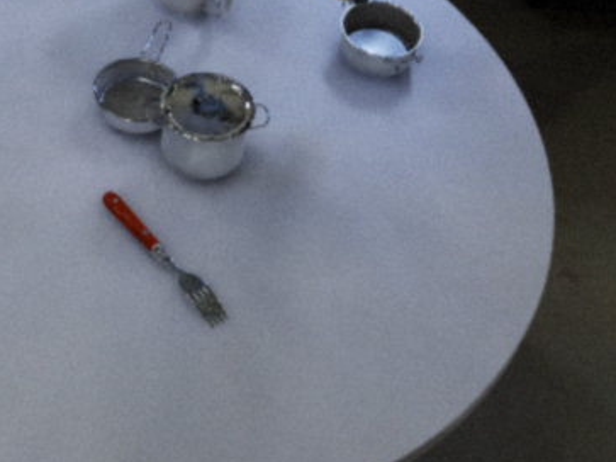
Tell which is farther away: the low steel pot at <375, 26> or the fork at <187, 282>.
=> The low steel pot
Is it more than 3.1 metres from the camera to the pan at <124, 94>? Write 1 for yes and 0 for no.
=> 0
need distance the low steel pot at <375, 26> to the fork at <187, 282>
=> Around 0.46 metres
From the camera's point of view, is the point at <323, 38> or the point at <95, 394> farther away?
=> The point at <323, 38>
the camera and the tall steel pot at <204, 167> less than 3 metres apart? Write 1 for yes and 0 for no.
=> 1
